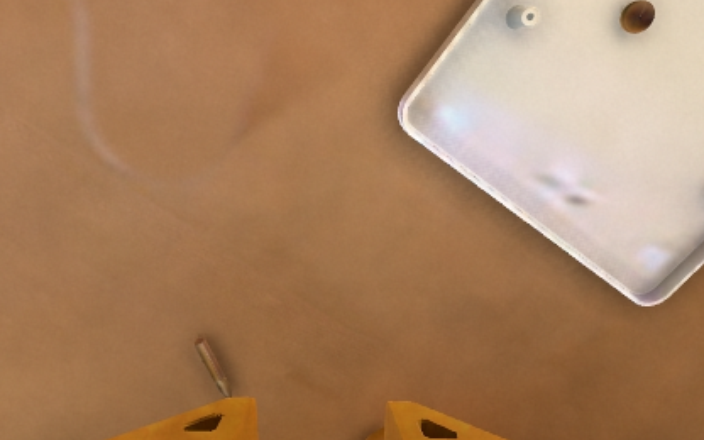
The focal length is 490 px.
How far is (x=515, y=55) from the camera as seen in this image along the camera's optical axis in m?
0.140

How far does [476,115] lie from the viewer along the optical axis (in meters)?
0.145

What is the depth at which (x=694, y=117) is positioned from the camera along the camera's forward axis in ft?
0.504

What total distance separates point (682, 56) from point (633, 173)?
3.5cm

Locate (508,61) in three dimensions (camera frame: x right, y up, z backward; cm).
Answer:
(4.3, 4.5, -14.1)

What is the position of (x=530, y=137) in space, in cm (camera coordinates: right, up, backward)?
(5.2, 2.5, -15.0)

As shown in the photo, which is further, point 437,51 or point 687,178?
point 687,178

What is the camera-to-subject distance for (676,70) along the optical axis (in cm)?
14.8

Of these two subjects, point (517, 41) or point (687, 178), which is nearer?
point (517, 41)

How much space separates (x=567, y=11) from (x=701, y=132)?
0.058m

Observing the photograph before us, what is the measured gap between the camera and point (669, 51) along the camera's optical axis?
14.5 centimetres

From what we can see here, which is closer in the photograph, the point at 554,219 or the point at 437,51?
the point at 437,51

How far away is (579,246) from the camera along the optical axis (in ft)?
0.543

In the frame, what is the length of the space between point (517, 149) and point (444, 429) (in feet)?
0.311

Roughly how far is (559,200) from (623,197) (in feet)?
0.067

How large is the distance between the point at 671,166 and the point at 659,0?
0.049 meters

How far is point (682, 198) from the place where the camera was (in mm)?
163

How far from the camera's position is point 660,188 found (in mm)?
161

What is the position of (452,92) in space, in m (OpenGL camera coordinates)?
(0.028, 0.037, -0.142)

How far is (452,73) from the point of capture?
14.0cm

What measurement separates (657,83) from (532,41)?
4.0 cm
